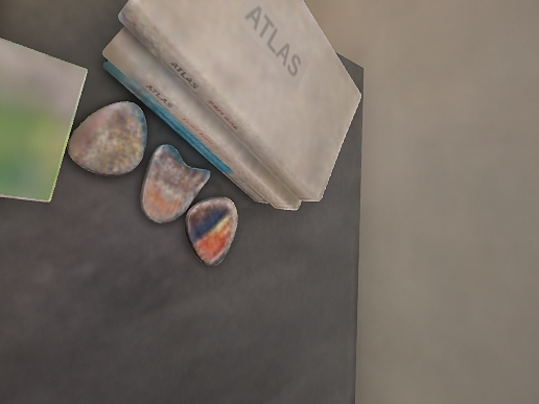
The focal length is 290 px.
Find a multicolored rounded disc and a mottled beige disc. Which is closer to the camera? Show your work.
Multicolored rounded disc: pixel (211, 242), depth: about 29.1 cm
Mottled beige disc: pixel (124, 122), depth: about 24.3 cm
Comparison: 24.3 < 29.1
Closer to the camera: mottled beige disc
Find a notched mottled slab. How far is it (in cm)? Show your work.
Position in the image: (173, 196)
Edges: (147, 215), (183, 161)
Apparent span = sqrt((183 - 147)^2 + (215 - 161)^2) = 65 px
Real span: about 5.8 cm
Depth = focal length * real span / apparent span = 290 * 5.8 / 65 = 25.9 cm
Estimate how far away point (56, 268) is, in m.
0.215
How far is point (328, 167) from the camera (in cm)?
29.1
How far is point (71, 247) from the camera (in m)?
0.221
